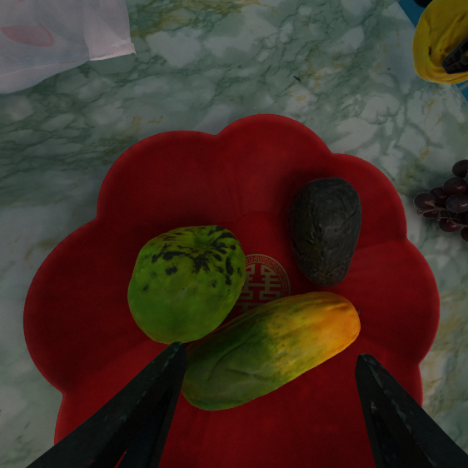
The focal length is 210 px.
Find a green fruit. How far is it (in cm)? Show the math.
Pixel: (187, 263)
Endpoints: (128, 290), (244, 279)
Span in the image = √((244 − 128)² + (290 − 279)²) = 117 px
Actual span ≈ 5.8 cm
Depth = focal length × actual span ÷ span in the image = 210 × 5.8 ÷ 117 = 10.4 cm
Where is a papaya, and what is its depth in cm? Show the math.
Pixel: (250, 365)
Endpoints: (182, 394), (349, 301)
Span in the image = √((349 − 182)² + (394 − 301)²) = 191 px
Actual span ≈ 11.8 cm
Depth = focal length × actual span ÷ span in the image = 210 × 11.8 ÷ 191 = 13.0 cm
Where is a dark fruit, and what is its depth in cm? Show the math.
Pixel: (320, 232)
Endpoints: (323, 177), (323, 286)
Span in the image = 286 − 177 = 109 px
Actual span ≈ 8.0 cm
Depth = focal length × actual span ÷ span in the image = 210 × 8.0 ÷ 109 = 15.4 cm
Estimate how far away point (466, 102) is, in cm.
28.7
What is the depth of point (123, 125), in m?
0.183
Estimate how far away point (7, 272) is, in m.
0.148
